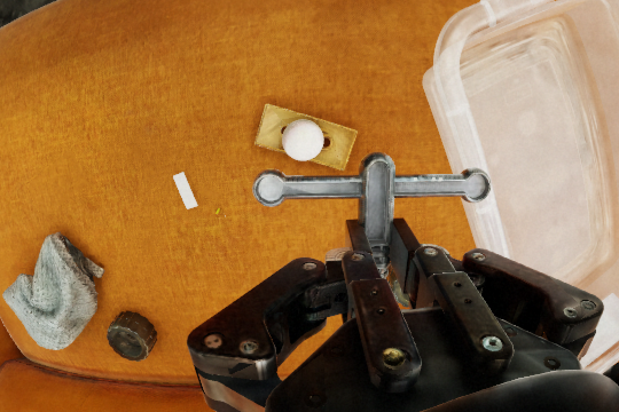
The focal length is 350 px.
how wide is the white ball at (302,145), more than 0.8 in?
Yes.
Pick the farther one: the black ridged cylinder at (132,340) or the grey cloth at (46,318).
The black ridged cylinder.
